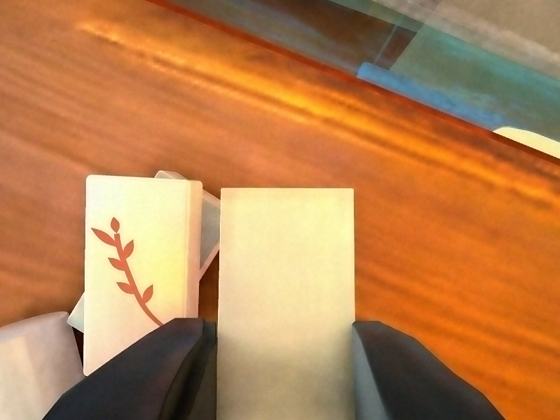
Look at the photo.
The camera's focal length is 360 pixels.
So how far away from us is the long wooden wedge block at (284, 229) in this picture, in centimetres? Use a full sentence. The estimated depth of the long wooden wedge block at (284, 229) from the camera is 8.1 centimeters.
Pixel (304, 268) vs pixel (115, 131): is the first one farther from the camera? (yes/no) No
The long wooden wedge block at (284, 229) from pixel (25, 11), distance, in centimetres? Use a full sentence. The real-world distance between the long wooden wedge block at (284, 229) and pixel (25, 11) is approximately 13.0 centimeters.
What distance is pixel (456, 127) from the camera at, in centimetres? Use a full sentence. Pixel (456, 127) has a depth from the camera of 12.9 centimeters.
